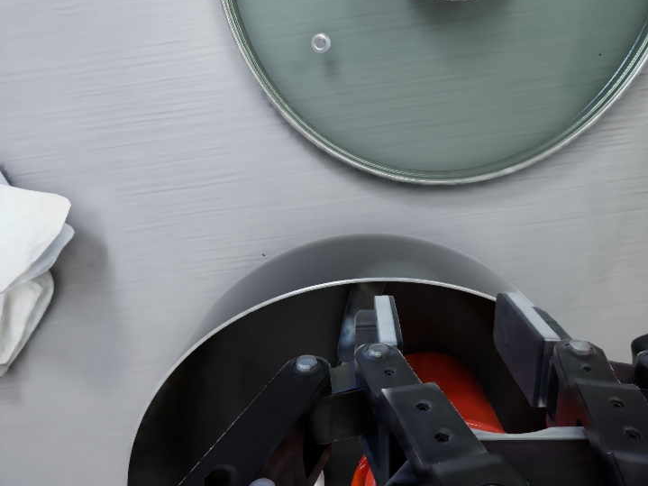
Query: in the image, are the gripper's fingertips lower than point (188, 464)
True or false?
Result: False.
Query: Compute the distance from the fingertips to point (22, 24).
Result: The gap is 272 millimeters.
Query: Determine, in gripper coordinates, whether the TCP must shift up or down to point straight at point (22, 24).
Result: It's up.
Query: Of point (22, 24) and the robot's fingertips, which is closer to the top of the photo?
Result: Point (22, 24) is nearer the top of the photo than the robot's fingertips.
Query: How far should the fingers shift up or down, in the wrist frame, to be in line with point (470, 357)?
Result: Jog 97 millimeters down.
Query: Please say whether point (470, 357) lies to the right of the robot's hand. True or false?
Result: True
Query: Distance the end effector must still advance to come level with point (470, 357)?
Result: About 126 millimeters along the axis.
